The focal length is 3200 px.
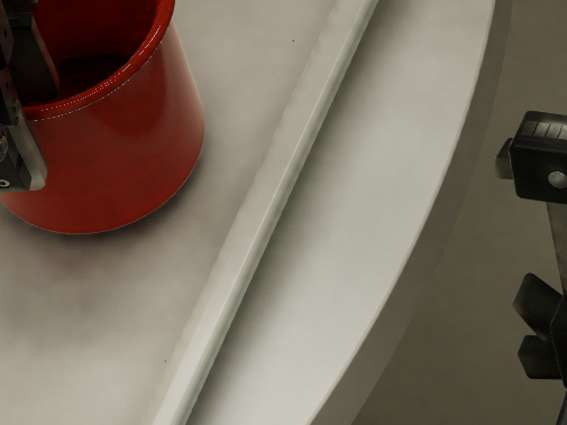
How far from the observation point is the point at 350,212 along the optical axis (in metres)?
1.082

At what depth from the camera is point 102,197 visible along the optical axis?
1071 mm

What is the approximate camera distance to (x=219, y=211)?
3.564 feet

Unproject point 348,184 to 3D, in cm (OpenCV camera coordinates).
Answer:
(2.2, -1.0, 108.9)

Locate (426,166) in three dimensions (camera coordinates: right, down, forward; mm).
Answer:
(48, -16, 1087)

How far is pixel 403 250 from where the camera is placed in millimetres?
1069

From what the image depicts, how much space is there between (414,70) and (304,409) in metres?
0.140

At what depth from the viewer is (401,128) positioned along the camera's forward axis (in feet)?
3.603

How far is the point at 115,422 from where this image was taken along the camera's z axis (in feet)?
3.430

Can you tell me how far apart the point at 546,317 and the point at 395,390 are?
2.959 ft

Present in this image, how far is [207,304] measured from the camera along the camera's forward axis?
1.034 meters

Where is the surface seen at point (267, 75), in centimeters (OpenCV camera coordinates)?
(-0.5, -4.8, 111.6)

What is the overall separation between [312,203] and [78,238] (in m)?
0.081

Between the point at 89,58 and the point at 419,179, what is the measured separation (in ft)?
0.431

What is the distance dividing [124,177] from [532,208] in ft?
3.007

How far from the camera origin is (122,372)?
1056 millimetres

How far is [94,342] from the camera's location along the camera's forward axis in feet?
3.495
